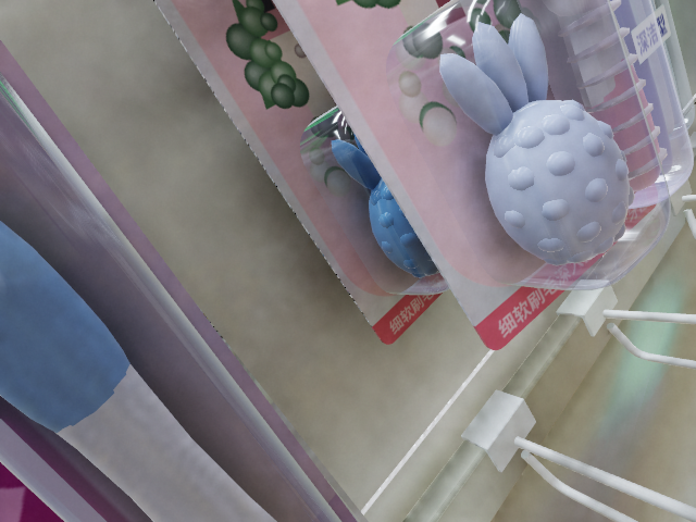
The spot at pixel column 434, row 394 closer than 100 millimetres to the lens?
No
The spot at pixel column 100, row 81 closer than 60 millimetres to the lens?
No
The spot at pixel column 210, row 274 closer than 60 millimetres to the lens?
No
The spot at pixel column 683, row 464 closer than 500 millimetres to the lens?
Yes
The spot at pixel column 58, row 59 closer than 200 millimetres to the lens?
Yes
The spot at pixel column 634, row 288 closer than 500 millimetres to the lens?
Yes
